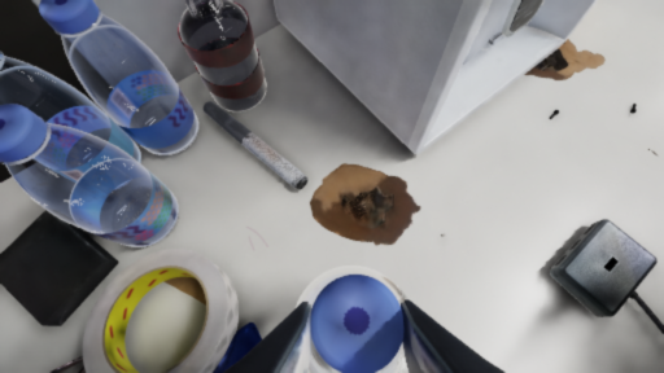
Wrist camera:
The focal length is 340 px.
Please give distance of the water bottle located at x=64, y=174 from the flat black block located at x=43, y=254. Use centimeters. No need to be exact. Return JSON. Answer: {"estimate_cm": 14}
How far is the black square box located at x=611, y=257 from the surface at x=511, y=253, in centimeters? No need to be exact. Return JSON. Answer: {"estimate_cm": 8}
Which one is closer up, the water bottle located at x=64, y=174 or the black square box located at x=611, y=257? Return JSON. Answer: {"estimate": "water bottle"}
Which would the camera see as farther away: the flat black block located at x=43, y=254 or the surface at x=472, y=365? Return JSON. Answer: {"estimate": "flat black block located at x=43, y=254"}
